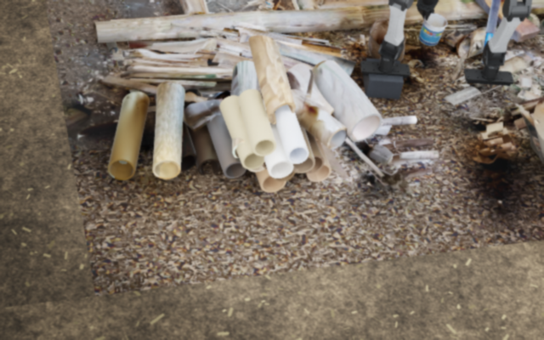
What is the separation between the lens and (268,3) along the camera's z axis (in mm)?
4692

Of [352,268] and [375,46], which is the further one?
[375,46]

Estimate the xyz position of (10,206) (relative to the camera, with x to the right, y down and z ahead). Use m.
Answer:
(-0.909, 0.126, 3.674)

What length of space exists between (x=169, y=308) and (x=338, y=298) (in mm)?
569

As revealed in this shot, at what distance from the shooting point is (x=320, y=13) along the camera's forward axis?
449.1cm

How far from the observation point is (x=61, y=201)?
3716 mm

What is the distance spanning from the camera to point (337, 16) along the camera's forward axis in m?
4.502

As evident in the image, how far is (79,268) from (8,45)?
121.2cm

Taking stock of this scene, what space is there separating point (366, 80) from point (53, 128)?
126.4cm

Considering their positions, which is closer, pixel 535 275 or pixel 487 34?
pixel 535 275

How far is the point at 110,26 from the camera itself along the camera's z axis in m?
4.251

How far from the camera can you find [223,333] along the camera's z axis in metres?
3.394

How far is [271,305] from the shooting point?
3.497m

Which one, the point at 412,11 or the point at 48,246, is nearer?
the point at 48,246

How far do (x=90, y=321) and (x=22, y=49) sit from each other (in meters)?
1.398

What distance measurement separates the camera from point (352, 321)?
3.488 metres

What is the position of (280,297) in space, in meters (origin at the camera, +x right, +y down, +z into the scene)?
(0.027, 0.427, 3.524)
